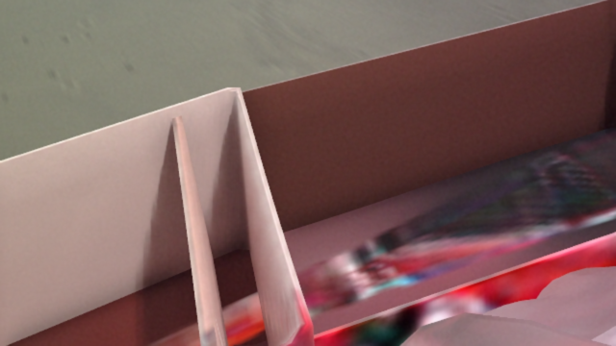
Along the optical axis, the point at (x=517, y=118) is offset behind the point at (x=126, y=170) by 7.0 cm.
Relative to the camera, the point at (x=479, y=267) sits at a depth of 34.7 cm.
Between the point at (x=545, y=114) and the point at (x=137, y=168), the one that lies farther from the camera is the point at (x=545, y=114).
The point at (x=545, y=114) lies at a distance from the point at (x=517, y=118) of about 1.1 cm.
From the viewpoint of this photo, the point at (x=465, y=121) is 41.1 cm away.
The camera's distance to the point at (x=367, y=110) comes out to 39.4 cm.
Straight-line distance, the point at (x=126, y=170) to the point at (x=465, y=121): 11.7 cm.
